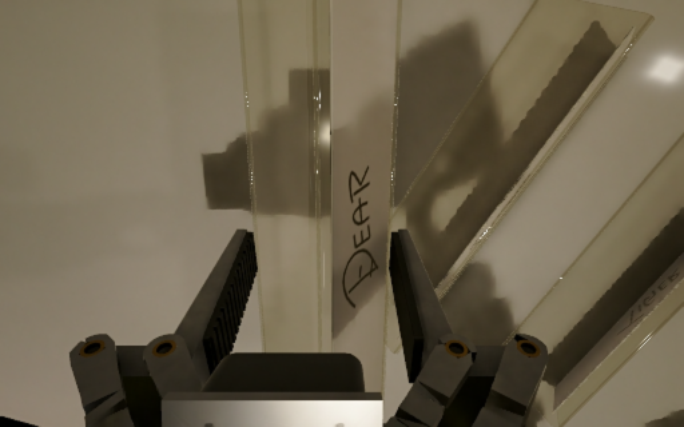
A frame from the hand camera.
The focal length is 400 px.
Looking at the surface at (237, 282) and the surface at (502, 363), what sits nearer the lens is the surface at (502, 363).
Looking at the surface at (432, 426) and the surface at (155, 403), what sits nearer the lens is the surface at (432, 426).
Looking at the surface at (112, 347) and the surface at (90, 216), what sits nearer the lens is the surface at (112, 347).
As the crow flies, the surface at (147, 219) to the surface at (432, 426) is two hundred eleven millimetres.
The surface at (147, 219) has a depth from the camera of two hundred forty-one millimetres.
